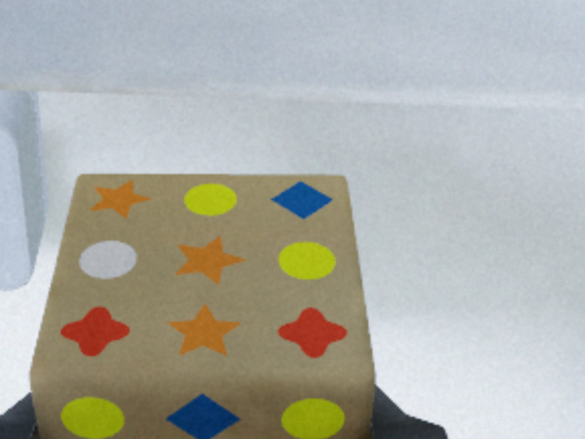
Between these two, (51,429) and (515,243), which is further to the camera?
(515,243)

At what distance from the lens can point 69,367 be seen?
0.151 meters

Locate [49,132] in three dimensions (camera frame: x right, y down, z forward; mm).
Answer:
(-74, -26, 285)

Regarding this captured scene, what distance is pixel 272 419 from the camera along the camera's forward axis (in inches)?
6.20

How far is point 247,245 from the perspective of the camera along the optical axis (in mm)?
176

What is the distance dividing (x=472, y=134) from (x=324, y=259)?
0.437ft

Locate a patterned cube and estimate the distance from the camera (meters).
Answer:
[179,298], 0.164 meters

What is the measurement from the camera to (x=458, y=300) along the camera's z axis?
0.337 m

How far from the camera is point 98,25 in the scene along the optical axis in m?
0.197

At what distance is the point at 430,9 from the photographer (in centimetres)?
21.6

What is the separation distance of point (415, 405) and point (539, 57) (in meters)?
0.203

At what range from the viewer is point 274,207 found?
0.608ft

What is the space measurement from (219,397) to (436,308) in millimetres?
195

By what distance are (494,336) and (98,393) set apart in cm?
22.3

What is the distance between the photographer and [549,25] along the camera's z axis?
0.212 metres

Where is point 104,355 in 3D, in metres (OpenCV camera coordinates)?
(-0.030, 0.022, 0.153)
